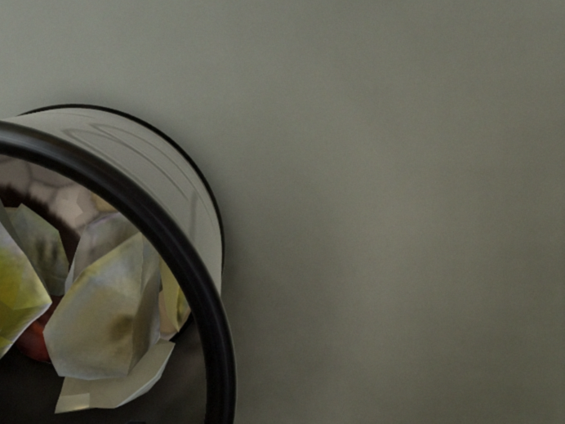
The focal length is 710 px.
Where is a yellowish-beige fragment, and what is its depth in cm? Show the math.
Pixel: (111, 328)
Edges: (59, 375), (159, 260)
Span in pixels = √((159 - 59)² + (375 - 260)²) = 152 px
Physical span ≈ 3.7 cm
Depth = focal length × physical span / span in pixels = 710 × 3.7 / 152 = 17.3 cm
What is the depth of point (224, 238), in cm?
21.3
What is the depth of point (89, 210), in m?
0.184
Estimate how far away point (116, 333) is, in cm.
17.1
